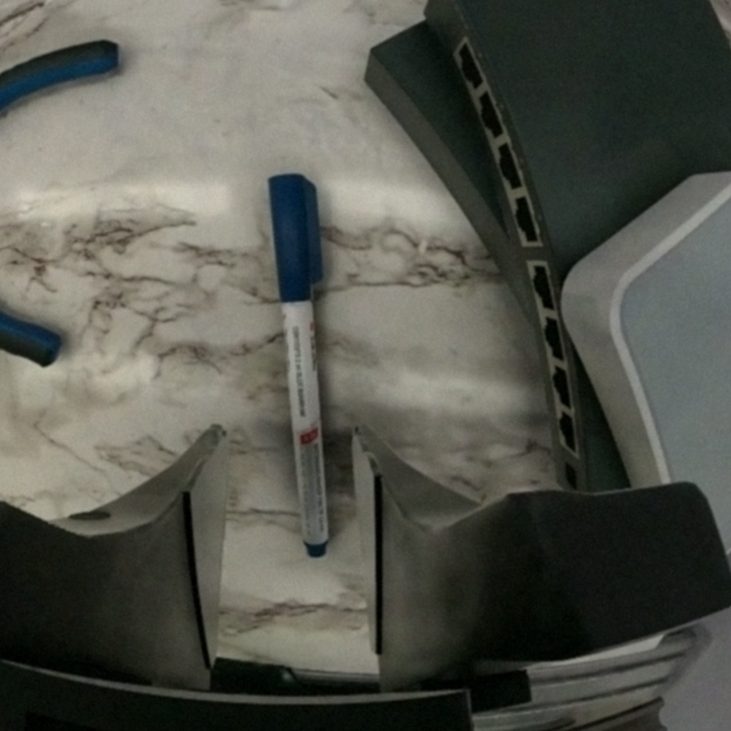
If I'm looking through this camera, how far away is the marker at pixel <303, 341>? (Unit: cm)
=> approx. 14.5 cm
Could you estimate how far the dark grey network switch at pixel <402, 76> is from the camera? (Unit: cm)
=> approx. 11.2 cm
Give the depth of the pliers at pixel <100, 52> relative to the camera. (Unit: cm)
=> approx. 11.2 cm
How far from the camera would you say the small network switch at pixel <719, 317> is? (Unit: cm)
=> approx. 8.4 cm
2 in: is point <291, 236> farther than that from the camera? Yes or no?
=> yes
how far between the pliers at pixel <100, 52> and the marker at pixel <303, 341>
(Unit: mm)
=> approx. 129 mm
